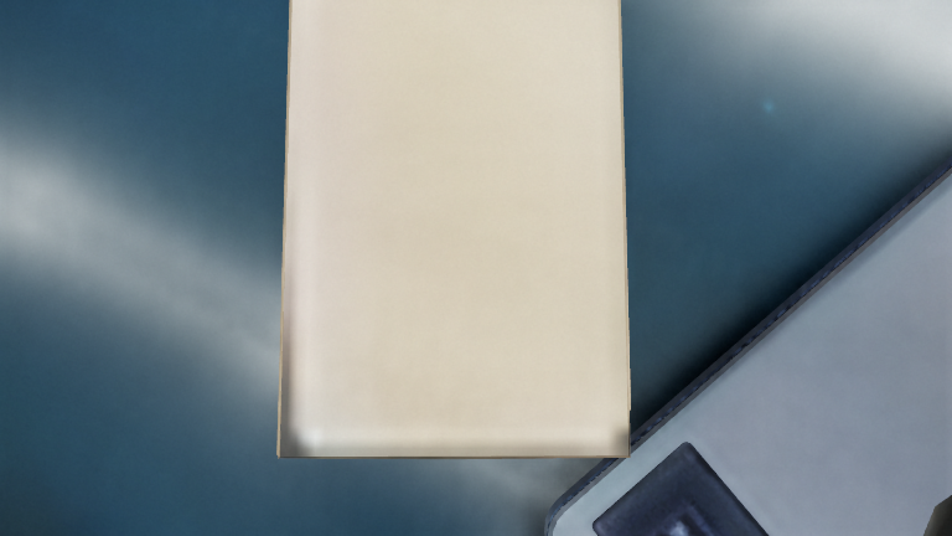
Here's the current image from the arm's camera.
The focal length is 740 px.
Before approaching the spot at pixel <71, 142>, the arm must first move 0.134 metres left and 0.001 metres up.
The lateral move that lines the hand up with the spot at pixel <898, 272> is 0.131 metres right.
For the fingertips to be even with the spot at pixel <71, 142>, the arm must advance 0.150 metres.
The left-right offset of the spot at pixel <270, 315> with respect to the end effector is 0.065 metres left.
Depth-wise, along the approach, the spot at pixel <270, 315> lies in front of the fingers by 0.117 metres.
The approach depth from the fingertips to the spot at pixel <898, 272> is about 0.108 metres.
